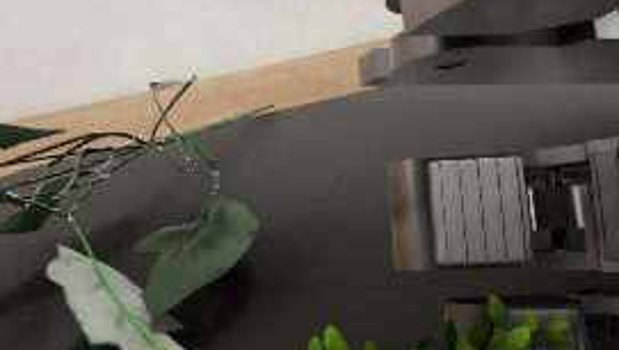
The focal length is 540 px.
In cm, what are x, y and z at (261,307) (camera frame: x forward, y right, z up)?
(19.6, -1.9, -4.8)

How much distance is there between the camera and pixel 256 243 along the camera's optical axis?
23.1 cm

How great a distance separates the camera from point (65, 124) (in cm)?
41.1

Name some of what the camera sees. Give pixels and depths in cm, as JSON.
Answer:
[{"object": "green leafy stem", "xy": [103, 291], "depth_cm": 16.2}]

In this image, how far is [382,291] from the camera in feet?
0.649

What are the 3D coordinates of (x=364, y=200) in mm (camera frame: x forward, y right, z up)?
(252, 22, -11)

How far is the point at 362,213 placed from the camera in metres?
0.242

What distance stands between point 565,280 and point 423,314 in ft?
0.160

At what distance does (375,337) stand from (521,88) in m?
0.217

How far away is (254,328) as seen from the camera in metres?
0.188

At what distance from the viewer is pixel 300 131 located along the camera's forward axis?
1.075 ft

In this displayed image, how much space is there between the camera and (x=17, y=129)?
21.1 cm

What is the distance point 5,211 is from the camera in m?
0.284
